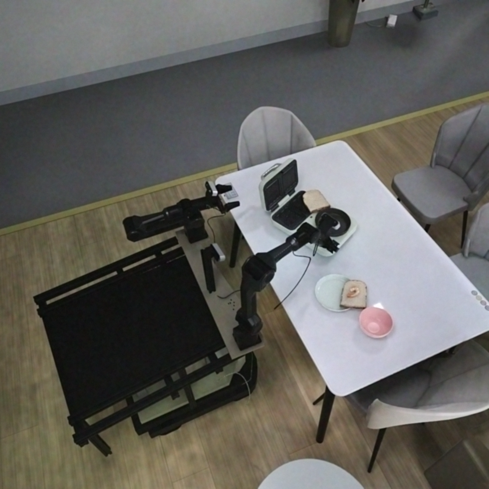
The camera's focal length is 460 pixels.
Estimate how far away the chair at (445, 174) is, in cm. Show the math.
True size ~ 72.1 cm
Edge pixels: (423, 222), (478, 104)
Size in pixels = sqrt((478 - 423)**2 + (222 - 104)**2) = 130 px
Depth = focal length * true size / size in pixels = 460 * 72.1 / 130 = 255.1 cm
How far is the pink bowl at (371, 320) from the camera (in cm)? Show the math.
True size ~ 12.8 cm
Edge pixels: (363, 309), (387, 333)
Size in pixels = sqrt((387 - 363)**2 + (333 - 309)**2) = 34 px
Depth = focal length * true size / size in pixels = 460 * 12.8 / 34 = 173.2 cm
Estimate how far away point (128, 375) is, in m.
1.77
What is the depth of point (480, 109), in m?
2.55
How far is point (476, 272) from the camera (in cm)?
230.7
